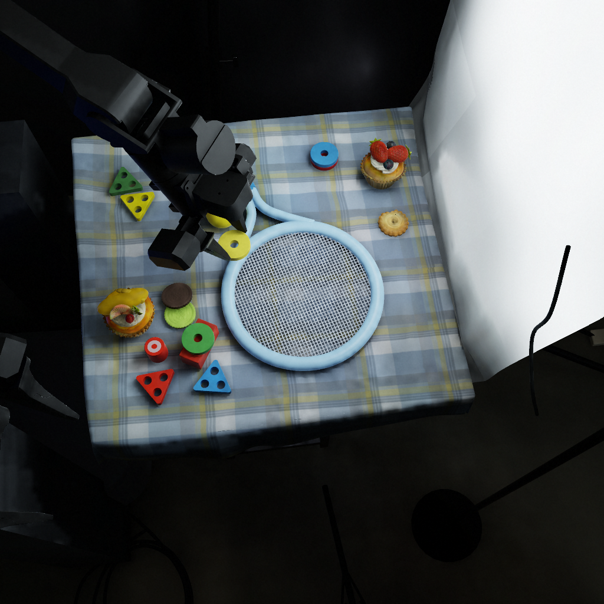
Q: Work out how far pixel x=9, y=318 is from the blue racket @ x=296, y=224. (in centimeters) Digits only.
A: 90.0
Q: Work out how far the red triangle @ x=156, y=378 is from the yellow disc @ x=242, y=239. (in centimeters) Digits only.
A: 22.2
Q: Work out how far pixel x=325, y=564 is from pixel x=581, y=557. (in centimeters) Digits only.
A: 58.2
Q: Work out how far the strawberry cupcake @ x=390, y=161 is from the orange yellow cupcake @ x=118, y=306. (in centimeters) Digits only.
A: 44.1
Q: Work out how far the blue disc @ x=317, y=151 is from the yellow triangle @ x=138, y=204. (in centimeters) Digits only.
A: 28.8
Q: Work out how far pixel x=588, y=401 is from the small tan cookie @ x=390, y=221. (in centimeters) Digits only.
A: 95.7
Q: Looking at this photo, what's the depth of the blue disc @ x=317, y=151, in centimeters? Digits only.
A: 106.5
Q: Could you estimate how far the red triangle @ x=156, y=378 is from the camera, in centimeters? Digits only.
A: 92.2
